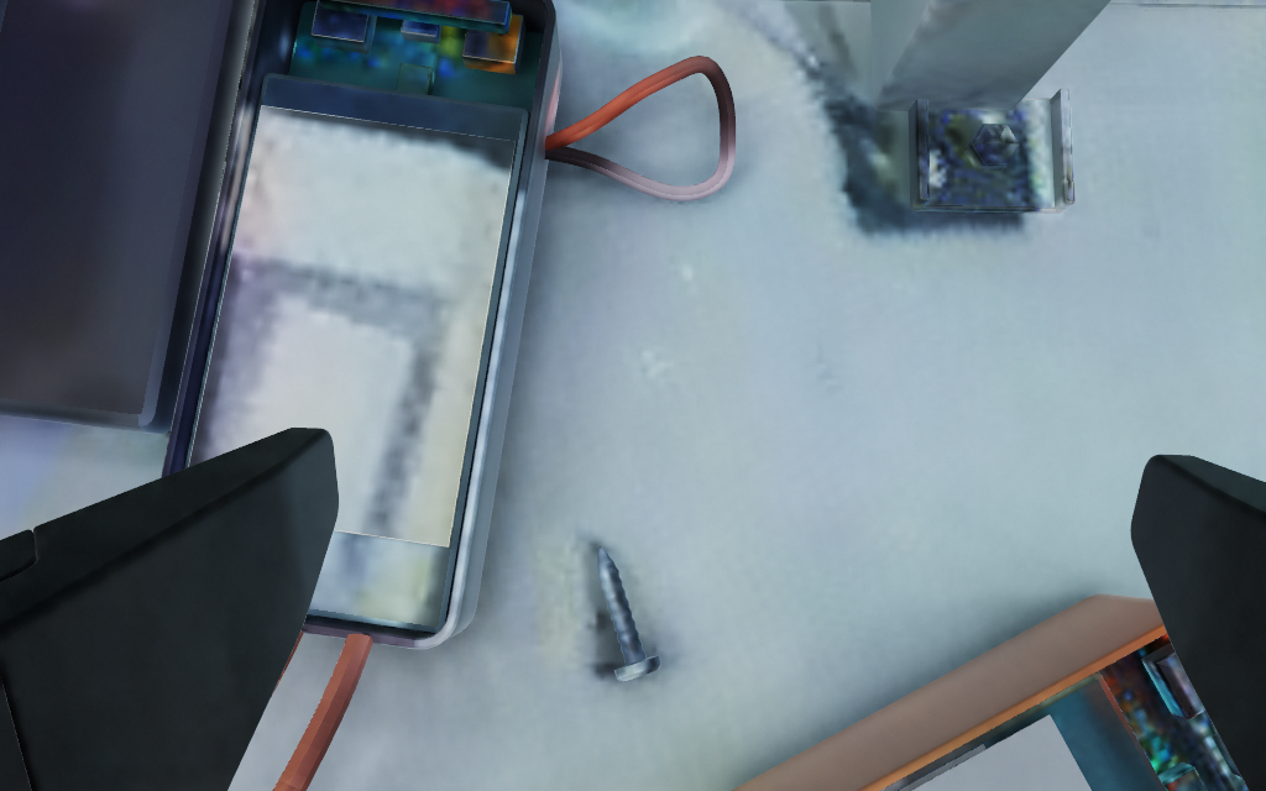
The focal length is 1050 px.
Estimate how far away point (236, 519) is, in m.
0.090
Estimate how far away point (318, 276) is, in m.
0.231
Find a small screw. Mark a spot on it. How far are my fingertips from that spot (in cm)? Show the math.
Where the fingertips would meet: pixel (733, 488), depth ≈ 11.4 cm
Small screw: pixel (612, 591), depth ≈ 24.5 cm
Ahead = object depth - fingertip depth = 24.5 - 11.4 = 13.1 cm
Right of the fingertips ≈ -1.6 cm
Down from the fingertips ≈ 3.5 cm
Distance = √(ahead² + right² + down²) = √(13.1² + (-1.6)² + 3.5²) = 13.7 cm
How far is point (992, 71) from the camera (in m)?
0.244
